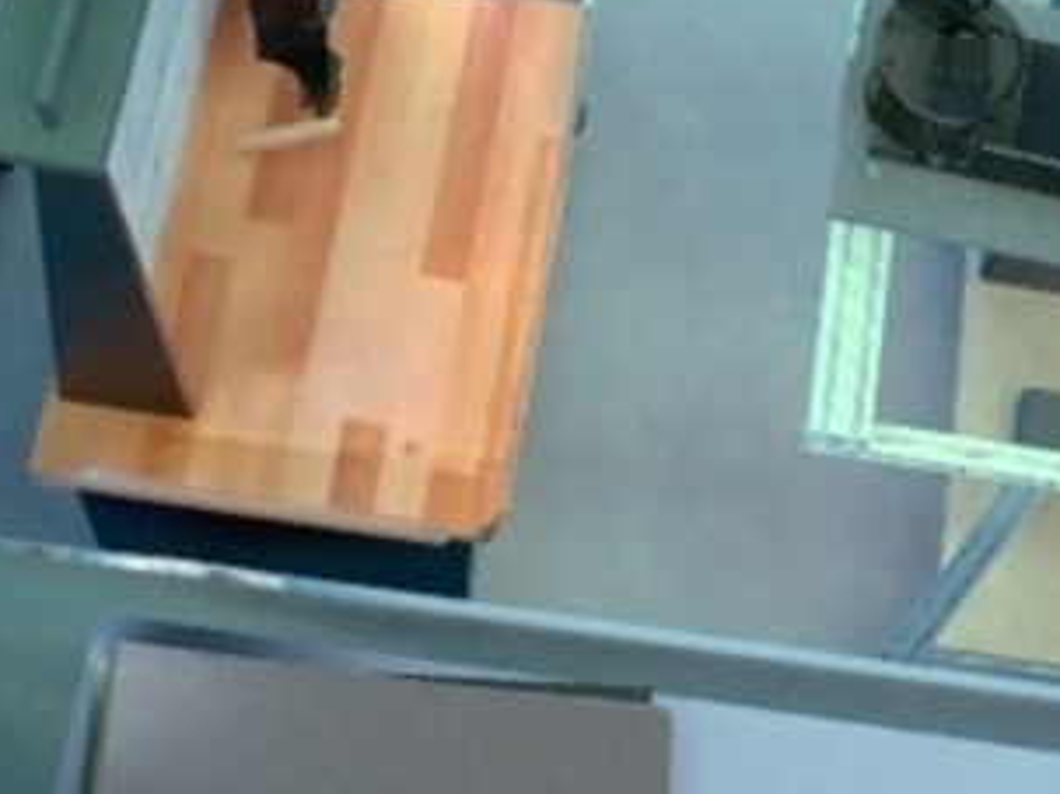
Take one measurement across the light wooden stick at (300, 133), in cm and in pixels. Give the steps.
Actual size: about 6.9 cm
Opposite edges: (235, 147), (338, 126)
Apparent size = sqrt((338 - 235)^2 + (147 - 126)^2) = 105 px
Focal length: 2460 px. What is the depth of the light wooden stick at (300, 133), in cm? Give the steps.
Distance from the camera = focal length * actual size / apparent size = 2460 * 6.9 / 105 = 161.7 cm
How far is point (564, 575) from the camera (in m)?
2.109
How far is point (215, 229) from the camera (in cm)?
161.4
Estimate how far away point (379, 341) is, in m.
1.600
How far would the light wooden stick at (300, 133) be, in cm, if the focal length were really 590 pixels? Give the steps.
Distance from the camera = focal length * actual size / apparent size = 590 * 6.9 / 105 = 38.8 cm
